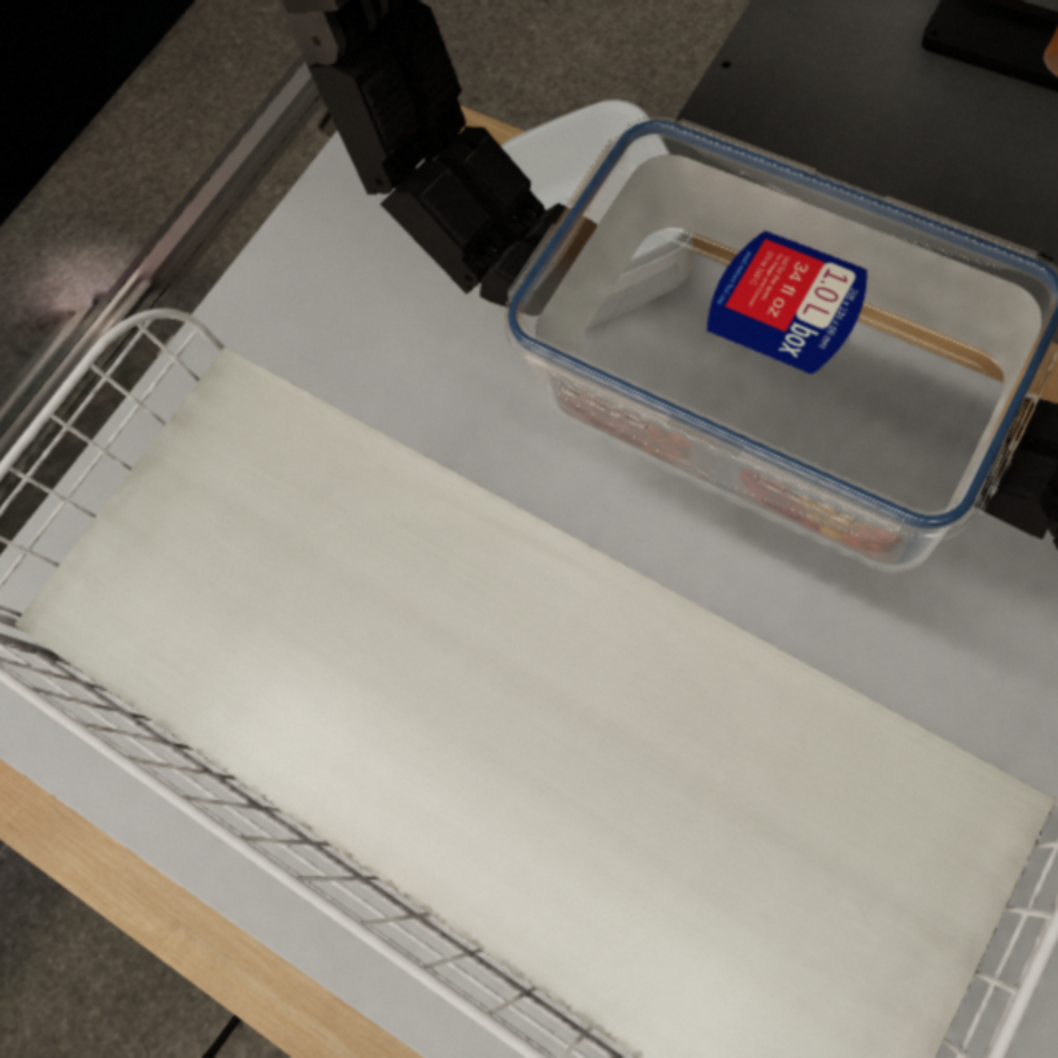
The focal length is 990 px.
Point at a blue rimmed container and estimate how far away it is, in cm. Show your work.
Position in the image: (865, 387)
Endpoints: (543, 238), (1026, 425)
Size in pixels = sqrt((1026 - 543)^2 + (425 - 238)^2) = 518 px
Physical size ≈ 19.4 cm
Distance = focal length * physical size / size in pixels = 990 * 19.4 / 518 = 37.1 cm
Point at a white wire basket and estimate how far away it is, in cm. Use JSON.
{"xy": [346, 645], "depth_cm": 39.4}
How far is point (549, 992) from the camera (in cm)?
34.4
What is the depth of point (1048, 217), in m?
0.915
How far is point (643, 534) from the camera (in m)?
0.612
